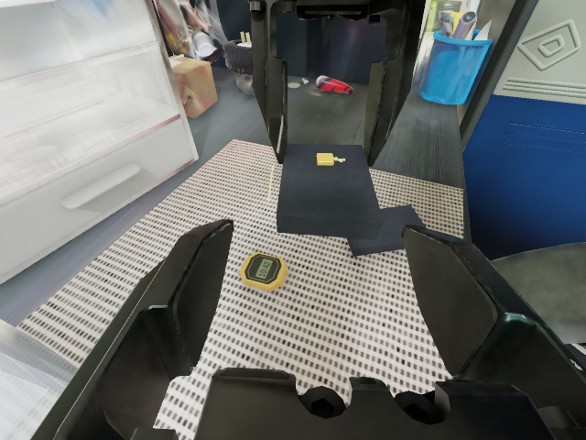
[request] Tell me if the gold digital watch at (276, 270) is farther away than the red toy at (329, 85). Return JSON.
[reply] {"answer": false}
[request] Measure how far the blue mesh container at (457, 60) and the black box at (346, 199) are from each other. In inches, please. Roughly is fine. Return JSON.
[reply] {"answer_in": 18}
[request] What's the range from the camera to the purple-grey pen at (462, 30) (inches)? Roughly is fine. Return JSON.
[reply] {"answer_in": 16}
